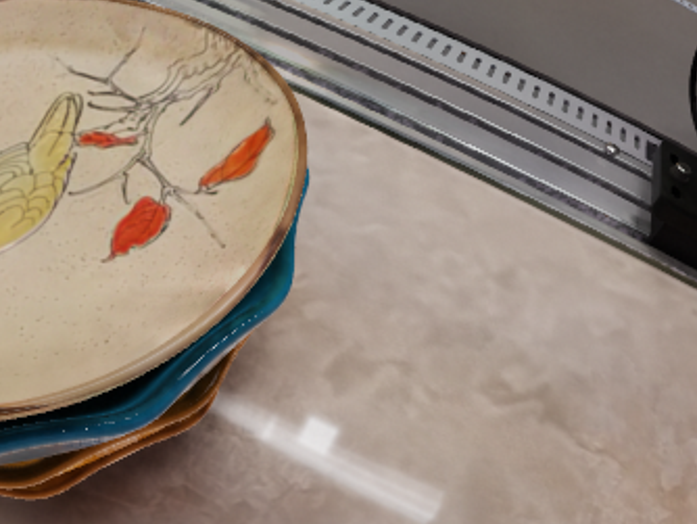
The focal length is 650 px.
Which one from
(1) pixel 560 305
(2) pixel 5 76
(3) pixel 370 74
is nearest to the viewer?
(2) pixel 5 76

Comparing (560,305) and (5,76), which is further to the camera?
(560,305)

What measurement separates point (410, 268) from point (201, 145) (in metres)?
0.111

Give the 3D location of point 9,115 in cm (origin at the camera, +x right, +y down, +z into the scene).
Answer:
(-12.1, -4.9, 20.4)

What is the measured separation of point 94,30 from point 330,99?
0.143 meters

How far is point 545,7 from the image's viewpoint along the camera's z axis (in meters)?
0.504

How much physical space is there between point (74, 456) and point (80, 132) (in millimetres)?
114

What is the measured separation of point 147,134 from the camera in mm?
211

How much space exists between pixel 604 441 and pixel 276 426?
0.431 feet

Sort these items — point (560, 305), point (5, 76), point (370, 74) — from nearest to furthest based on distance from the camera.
point (5, 76) → point (560, 305) → point (370, 74)

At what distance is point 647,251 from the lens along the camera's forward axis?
1.083 ft

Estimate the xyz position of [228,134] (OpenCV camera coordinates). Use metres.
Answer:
(-0.040, -0.042, 0.211)

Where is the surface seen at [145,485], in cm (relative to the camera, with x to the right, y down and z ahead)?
(-6.3, 7.2, 19.0)

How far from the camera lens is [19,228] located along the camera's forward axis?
171 millimetres

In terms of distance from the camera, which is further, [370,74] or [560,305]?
[370,74]

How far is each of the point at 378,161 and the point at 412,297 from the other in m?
0.084

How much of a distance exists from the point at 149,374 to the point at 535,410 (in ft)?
0.509

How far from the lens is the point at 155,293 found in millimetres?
161

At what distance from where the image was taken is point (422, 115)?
35.6cm

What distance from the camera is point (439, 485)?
0.216 metres

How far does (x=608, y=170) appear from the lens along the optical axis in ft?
1.213

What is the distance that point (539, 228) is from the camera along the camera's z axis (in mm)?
319
